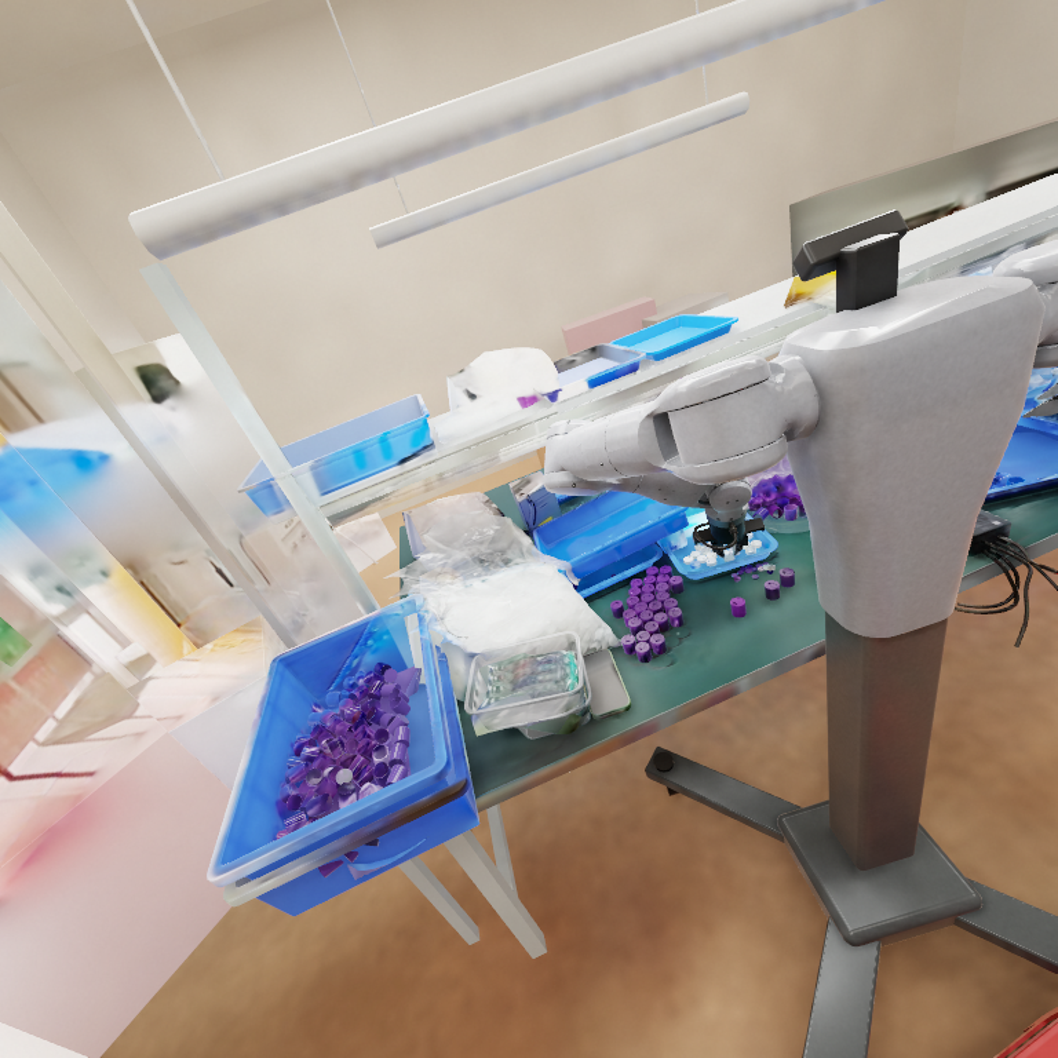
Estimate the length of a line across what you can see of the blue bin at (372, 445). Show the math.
Actual size ≈ 37.5 cm
Edges: (249, 498), (428, 424)
Size in pixels = √((428 - 249)² + (498 - 424)²) = 194 px
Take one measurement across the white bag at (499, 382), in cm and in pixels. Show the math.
Actual size ≈ 25.2 cm
Edges: (450, 405), (550, 360)
Size in pixels = √((550 - 450)² + (405 - 360)²) = 110 px
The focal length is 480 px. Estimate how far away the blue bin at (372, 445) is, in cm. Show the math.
Distance = focal length · actual size / size in pixels = 480 · 37.5 / 194 = 92.8 cm
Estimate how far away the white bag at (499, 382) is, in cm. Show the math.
Distance = focal length · actual size / size in pixels = 480 · 25.2 / 110 = 110.0 cm
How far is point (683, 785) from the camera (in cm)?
131.0
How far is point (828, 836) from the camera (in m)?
1.092
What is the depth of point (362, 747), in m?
0.843
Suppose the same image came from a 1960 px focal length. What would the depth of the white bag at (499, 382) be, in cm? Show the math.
Distance = focal length · actual size / size in pixels = 1960 · 25.2 / 110 = 449.0 cm
